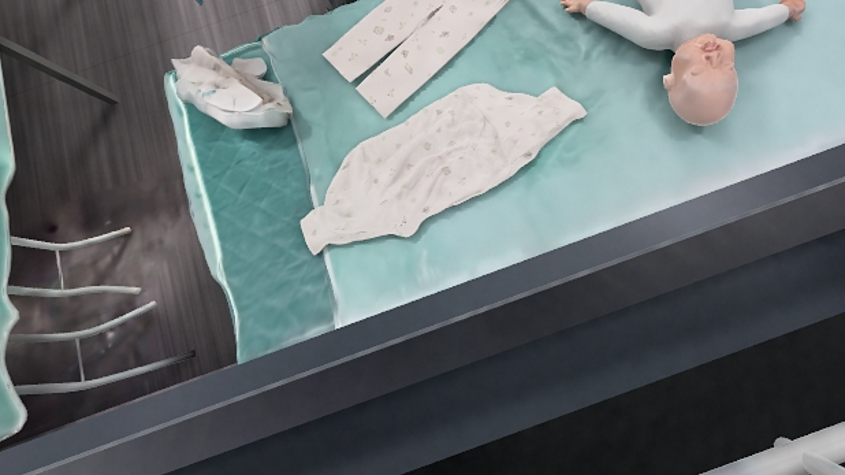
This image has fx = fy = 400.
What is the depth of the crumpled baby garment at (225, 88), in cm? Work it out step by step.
True span ≈ 20.2 cm
Endpoints: (178, 79), (289, 101)
Span in pixels = sqrt((289 - 178)^2 + (101 - 79)^2) = 113 px
Distance from the camera = focal length * true span / span in pixels = 400 * 20.2 / 113 = 71.5 cm
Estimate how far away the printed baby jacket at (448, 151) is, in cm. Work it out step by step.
True span ≈ 54.1 cm
Endpoints: (304, 236), (557, 89)
Span in pixels = sqrt((557 - 304)^2 + (236 - 89)^2) = 293 px
Distance from the camera = focal length * true span / span in pixels = 400 * 54.1 / 293 = 73.9 cm
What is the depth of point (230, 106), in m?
0.711
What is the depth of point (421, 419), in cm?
28.1
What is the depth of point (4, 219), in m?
0.912
